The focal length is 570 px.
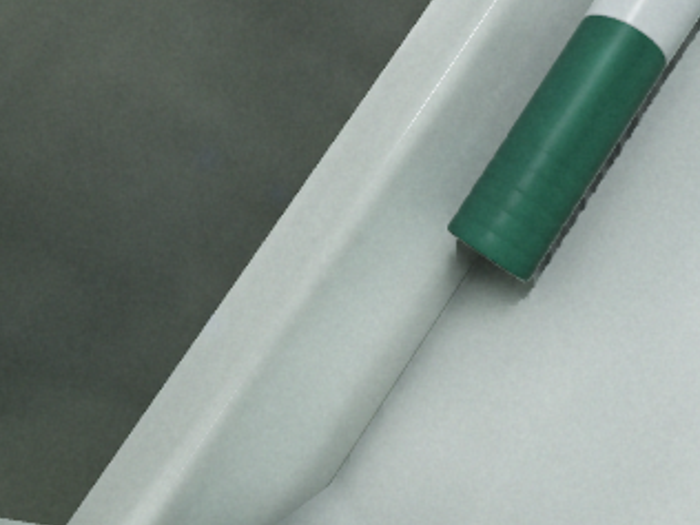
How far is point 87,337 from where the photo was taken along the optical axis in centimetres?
40.0

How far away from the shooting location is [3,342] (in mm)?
385

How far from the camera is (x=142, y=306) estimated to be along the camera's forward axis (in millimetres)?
404

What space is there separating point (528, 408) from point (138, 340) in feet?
1.196

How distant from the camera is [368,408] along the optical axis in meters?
0.108

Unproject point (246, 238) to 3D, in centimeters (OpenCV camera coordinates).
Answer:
(-6.3, -2.4, 40.8)

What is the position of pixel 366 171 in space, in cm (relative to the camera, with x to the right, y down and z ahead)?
(0.4, -1.6, 9.2)

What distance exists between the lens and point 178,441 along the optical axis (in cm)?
10.1

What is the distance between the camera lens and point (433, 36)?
0.313 feet

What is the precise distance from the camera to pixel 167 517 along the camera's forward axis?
102 millimetres

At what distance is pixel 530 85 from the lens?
3.65 inches

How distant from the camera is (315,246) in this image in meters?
0.095

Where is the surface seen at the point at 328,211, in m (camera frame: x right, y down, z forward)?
(-0.002, -0.010, 0.096)
